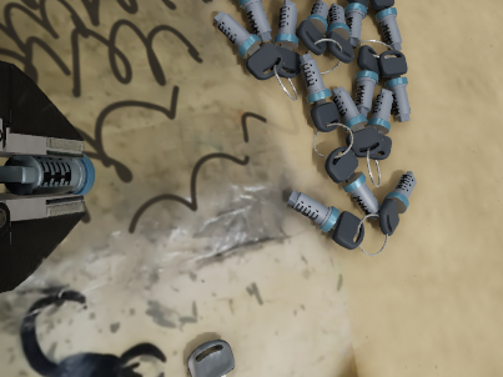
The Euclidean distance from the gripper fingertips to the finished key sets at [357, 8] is 29 centimeters.
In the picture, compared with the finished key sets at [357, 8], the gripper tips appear lower.
